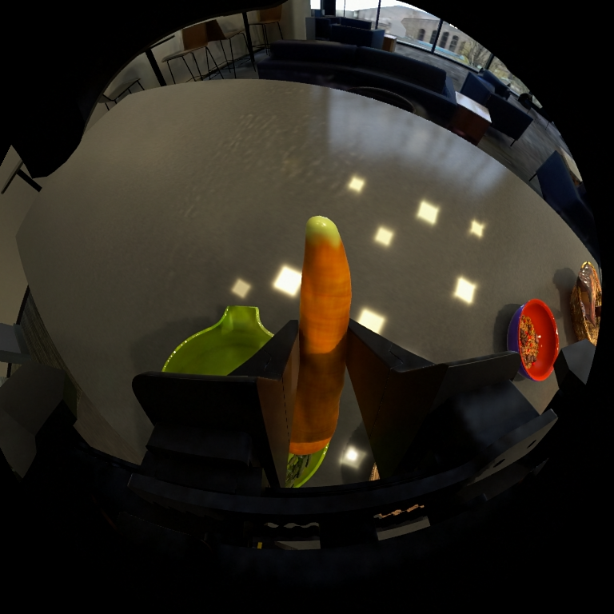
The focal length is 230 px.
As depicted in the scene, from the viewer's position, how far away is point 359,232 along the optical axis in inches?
13.27

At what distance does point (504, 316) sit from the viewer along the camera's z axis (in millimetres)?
300

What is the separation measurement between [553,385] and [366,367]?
53.7cm

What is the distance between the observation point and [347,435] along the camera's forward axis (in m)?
0.271

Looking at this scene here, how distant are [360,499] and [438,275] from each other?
36.0cm

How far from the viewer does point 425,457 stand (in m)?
0.043

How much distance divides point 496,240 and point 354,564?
0.508 metres

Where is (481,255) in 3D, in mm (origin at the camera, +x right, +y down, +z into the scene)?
(311, -92, 326)

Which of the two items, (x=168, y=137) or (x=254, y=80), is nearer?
(x=168, y=137)

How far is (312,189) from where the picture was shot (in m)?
0.358

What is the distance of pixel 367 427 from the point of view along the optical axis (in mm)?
79

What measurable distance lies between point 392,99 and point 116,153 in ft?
4.242

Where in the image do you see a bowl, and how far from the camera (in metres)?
[511, 337], 0.262 metres

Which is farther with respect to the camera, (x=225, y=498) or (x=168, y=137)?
(x=168, y=137)

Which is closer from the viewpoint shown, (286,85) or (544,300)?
(544,300)

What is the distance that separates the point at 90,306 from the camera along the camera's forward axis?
0.323 metres

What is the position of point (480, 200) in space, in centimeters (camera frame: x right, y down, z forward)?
(36.5, -22.4, 35.6)

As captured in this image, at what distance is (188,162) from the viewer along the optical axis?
0.392m
